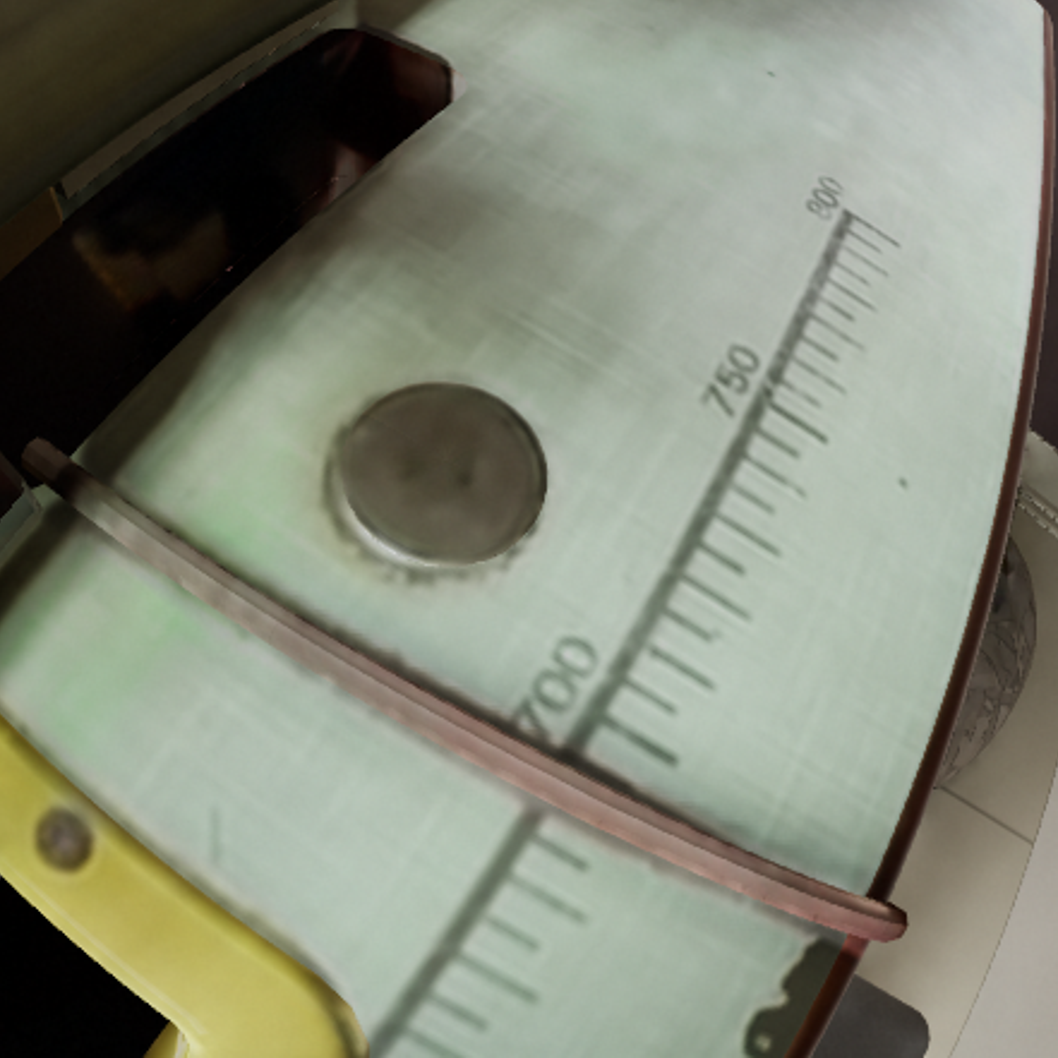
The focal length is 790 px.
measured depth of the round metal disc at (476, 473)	9 cm.
